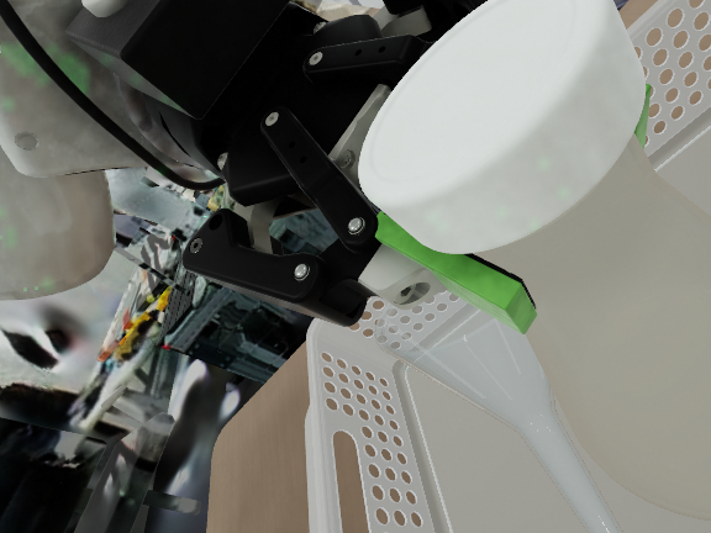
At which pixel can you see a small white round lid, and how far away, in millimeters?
[446,178], 63 millimeters

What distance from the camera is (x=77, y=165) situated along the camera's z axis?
184 mm

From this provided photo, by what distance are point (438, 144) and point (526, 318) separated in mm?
48

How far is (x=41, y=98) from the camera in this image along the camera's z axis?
168 mm

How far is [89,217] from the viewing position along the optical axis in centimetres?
25.1

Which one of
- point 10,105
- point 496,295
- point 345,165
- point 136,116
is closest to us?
point 496,295

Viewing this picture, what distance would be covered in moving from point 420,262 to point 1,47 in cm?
16.6

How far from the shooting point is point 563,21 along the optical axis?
62 mm

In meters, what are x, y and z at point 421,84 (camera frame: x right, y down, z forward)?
(0.015, -0.040, 0.090)

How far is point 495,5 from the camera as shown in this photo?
0.272ft

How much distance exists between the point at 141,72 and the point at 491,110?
0.355ft

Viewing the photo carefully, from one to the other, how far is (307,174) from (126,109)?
0.11 meters

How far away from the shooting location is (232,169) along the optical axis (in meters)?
0.15

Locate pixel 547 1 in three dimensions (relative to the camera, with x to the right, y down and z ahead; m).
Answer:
(0.033, -0.046, 0.069)

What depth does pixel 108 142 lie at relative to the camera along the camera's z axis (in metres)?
0.19

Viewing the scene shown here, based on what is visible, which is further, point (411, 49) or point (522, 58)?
point (411, 49)

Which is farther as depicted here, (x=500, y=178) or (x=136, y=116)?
(x=136, y=116)

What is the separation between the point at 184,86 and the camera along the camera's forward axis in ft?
0.44
